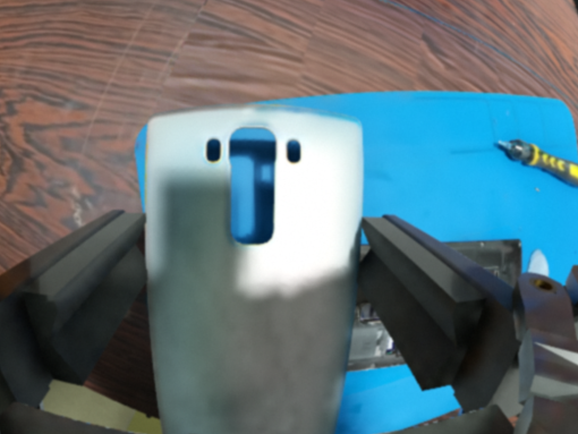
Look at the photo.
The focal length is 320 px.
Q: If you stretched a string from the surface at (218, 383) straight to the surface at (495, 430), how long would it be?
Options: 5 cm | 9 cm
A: 9 cm
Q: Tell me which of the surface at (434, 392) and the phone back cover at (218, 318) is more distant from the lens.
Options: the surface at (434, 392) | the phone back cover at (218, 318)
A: the surface at (434, 392)
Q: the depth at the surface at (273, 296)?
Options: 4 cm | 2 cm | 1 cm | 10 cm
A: 10 cm
